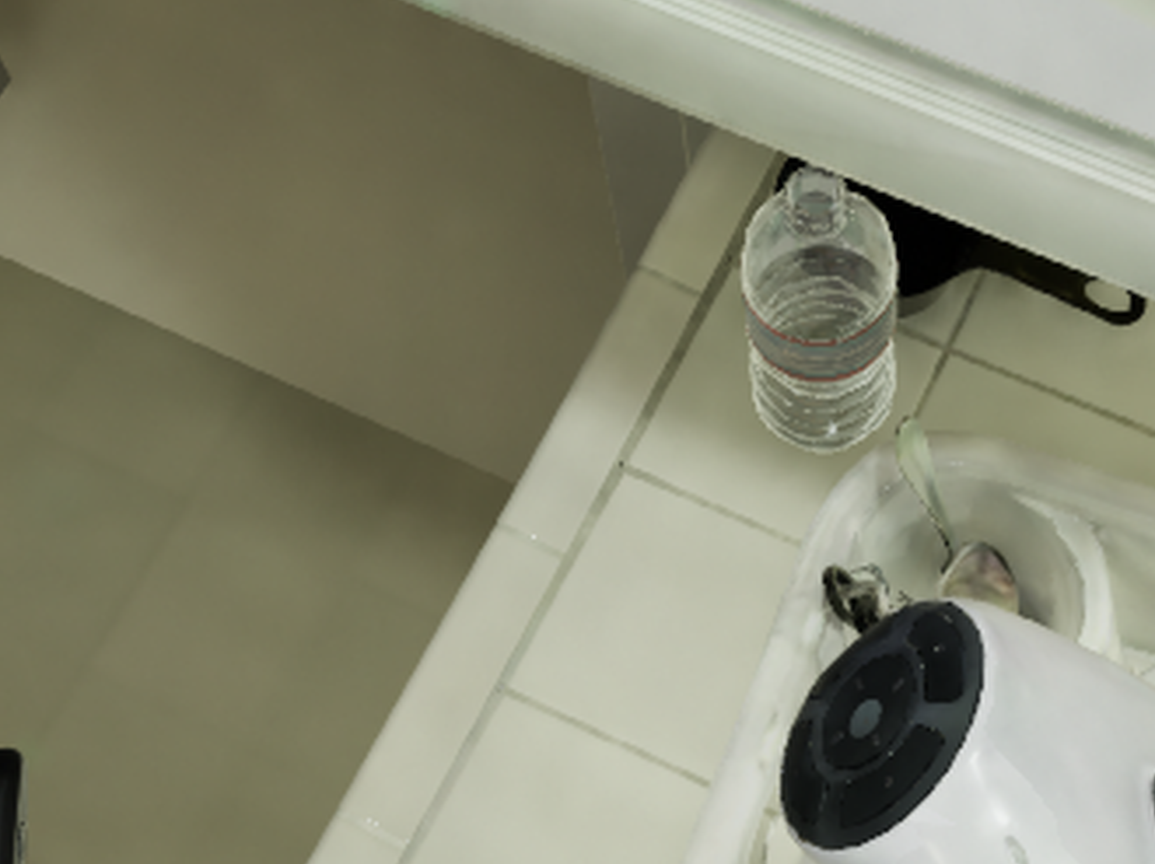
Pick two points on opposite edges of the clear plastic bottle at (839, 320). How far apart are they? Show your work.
Actual span ≈ 6.1 cm
Endpoints: (745, 320), (896, 320)
Apparent span = 896 − 745 = 151 px
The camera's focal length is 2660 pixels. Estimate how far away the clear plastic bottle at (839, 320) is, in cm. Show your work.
Depth = focal length × actual span / apparent span = 2660 × 6.1 / 151 = 107.5 cm
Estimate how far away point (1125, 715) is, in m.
0.655
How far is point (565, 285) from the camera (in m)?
2.237
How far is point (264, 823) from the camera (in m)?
2.019
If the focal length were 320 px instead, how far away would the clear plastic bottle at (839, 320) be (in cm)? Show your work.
Depth = focal length × actual span / apparent span = 320 × 6.1 / 151 = 12.9 cm
